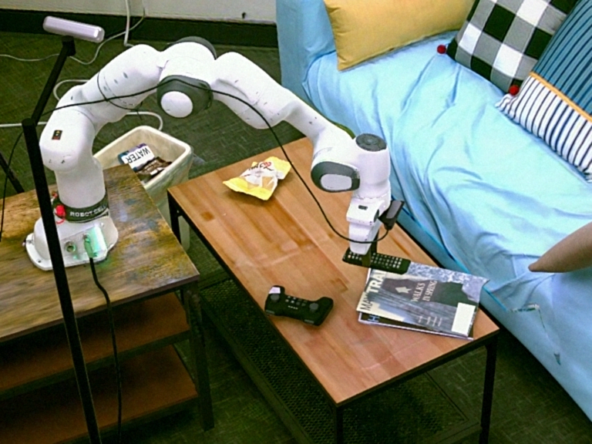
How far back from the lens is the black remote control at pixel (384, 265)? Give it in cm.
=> 304 cm
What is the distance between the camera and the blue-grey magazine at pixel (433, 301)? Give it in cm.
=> 308 cm
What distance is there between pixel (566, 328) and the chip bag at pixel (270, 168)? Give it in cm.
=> 90 cm
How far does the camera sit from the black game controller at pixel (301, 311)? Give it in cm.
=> 303 cm
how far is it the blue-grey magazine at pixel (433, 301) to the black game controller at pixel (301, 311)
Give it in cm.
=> 32 cm
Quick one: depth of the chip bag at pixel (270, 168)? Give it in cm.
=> 346 cm
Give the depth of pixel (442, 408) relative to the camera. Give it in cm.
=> 331 cm
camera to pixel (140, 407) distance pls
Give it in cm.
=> 330 cm
